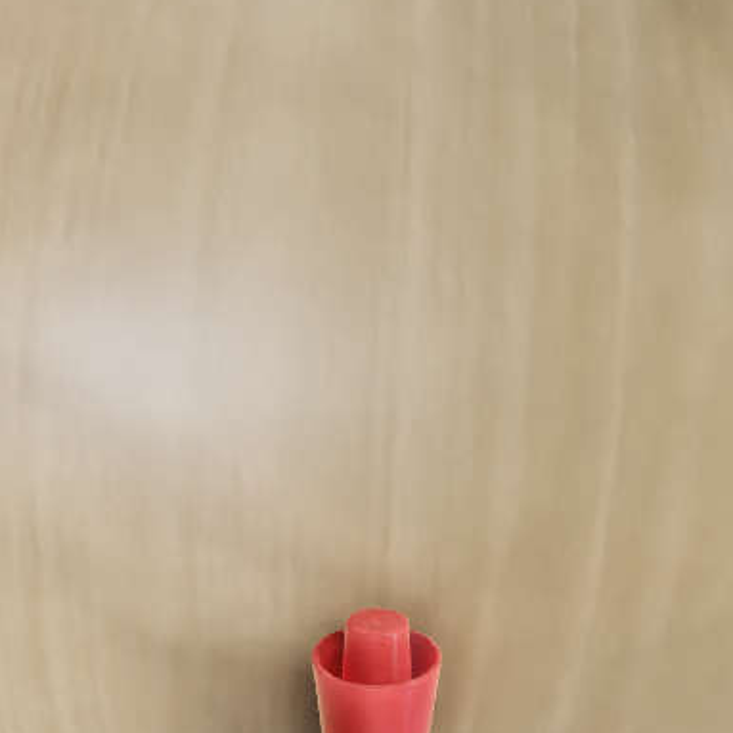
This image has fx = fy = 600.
Q: Report the depth value at the spot at pixel [443, 54]. Answer in a sentence.
A: The camera sees the spot at pixel [443, 54] at a depth of 0.086 m.
Q: What is the direct line distance between the spot at pixel [121, 529] and the spot at pixel [286, 454]? Answer in a sentence.
A: The direct distance between the spot at pixel [121, 529] and the spot at pixel [286, 454] works out to 0.029 m.
Q: Let me know the depth of the spot at pixel [693, 638]. Answer in a sentence.
A: The depth of the spot at pixel [693, 638] is 0.089 m.
Q: Tell me how far into the scene the spot at pixel [121, 529] sits, measured from the camera. Answer in a sentence.
A: The spot at pixel [121, 529] is at a depth of 0.087 m.
Q: I'd like to know the distance between the spot at pixel [693, 638] and the spot at pixel [41, 718]. Answer in a sentence.
A: The direct distance between the spot at pixel [693, 638] and the spot at pixel [41, 718] works out to 0.122 m.
Q: How far is the spot at pixel [575, 133] from where the picture was taken? Answer in a sentence.
A: The distance from the camera to the spot at pixel [575, 133] is 0.086 m.
Q: How far does the spot at pixel [443, 54] sit from the spot at pixel [575, 133]? Answer in a sentence.
A: The real-world distance between the spot at pixel [575, 133] and the spot at pixel [443, 54] is approximately 0.024 m.
